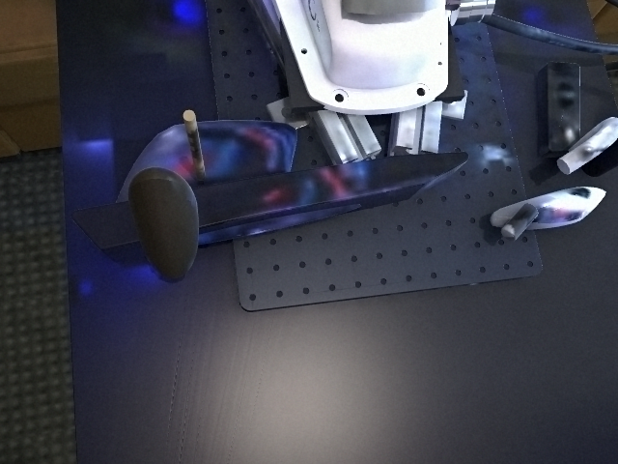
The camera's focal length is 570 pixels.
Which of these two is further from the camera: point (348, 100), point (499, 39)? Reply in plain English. It would be point (499, 39).
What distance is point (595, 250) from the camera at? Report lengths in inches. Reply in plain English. Approximately 23.8 inches.
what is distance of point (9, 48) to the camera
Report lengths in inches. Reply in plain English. It's about 35.2 inches away.
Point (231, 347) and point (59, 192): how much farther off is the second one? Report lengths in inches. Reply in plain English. It's 29.3 inches farther away.
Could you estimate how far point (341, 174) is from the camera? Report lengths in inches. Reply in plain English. Maybe 20.6 inches.
